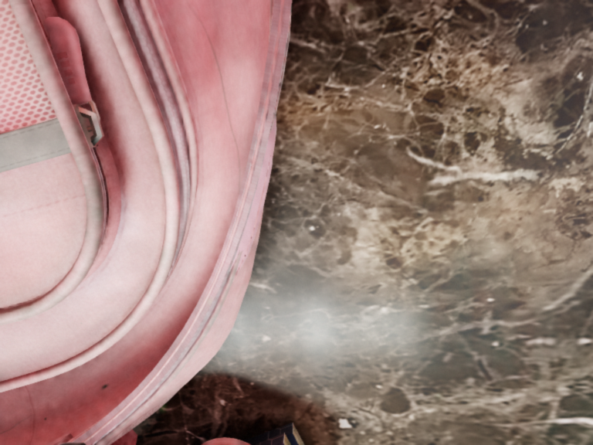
Length of the straight line joining the point at column 455, row 365 and the point at column 516, row 182?
A. 58 mm B. 98 mm
-> B
what depth is the point at column 15, row 66 at
A. 517 mm B. 54 mm C. 244 mm D. 115 mm
-> D
Next: the point at column 455, row 365 or the point at column 516, row 182, which is closer to the camera?
A. the point at column 455, row 365 B. the point at column 516, row 182
-> B
